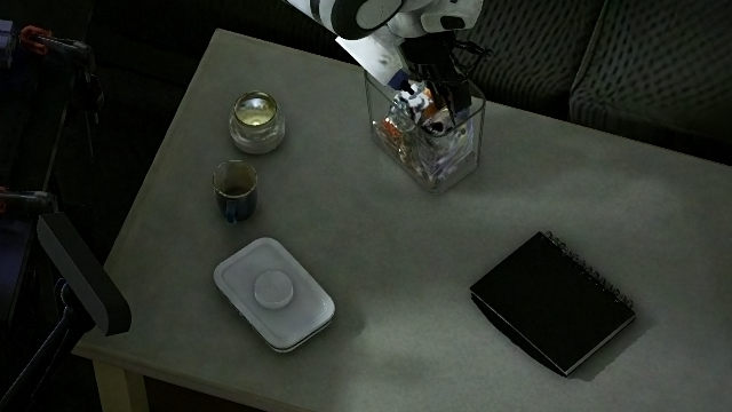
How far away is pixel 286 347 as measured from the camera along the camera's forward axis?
366.9cm

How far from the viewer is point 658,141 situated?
4015 mm

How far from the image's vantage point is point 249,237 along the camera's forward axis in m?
3.799

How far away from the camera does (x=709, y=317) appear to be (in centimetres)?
371.2

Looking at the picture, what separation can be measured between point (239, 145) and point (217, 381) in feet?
1.214

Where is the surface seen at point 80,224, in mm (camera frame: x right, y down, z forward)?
(-434, 29, 4231)

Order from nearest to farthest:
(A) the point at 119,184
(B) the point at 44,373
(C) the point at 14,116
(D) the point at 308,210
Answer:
(B) the point at 44,373 < (C) the point at 14,116 < (D) the point at 308,210 < (A) the point at 119,184

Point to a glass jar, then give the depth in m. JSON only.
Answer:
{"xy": [265, 126], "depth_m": 3.835}

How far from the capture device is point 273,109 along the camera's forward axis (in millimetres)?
3865

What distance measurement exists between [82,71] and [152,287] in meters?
0.323

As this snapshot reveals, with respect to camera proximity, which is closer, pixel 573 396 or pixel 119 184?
pixel 573 396

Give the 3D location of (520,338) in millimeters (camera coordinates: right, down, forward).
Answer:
(206, 176, 3698)

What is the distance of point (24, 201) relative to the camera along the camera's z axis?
3441 millimetres

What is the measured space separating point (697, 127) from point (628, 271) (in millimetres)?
318

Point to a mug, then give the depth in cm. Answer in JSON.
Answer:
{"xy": [229, 177], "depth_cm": 381.6}

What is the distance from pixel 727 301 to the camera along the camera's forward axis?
3.725 metres

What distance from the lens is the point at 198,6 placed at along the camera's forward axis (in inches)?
161.78

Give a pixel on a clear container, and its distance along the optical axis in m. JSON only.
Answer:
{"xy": [418, 159], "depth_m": 3.783}

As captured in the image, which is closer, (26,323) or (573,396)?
(573,396)

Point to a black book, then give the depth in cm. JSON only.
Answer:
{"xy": [517, 295], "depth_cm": 371.2}

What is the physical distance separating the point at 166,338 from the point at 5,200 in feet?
1.197
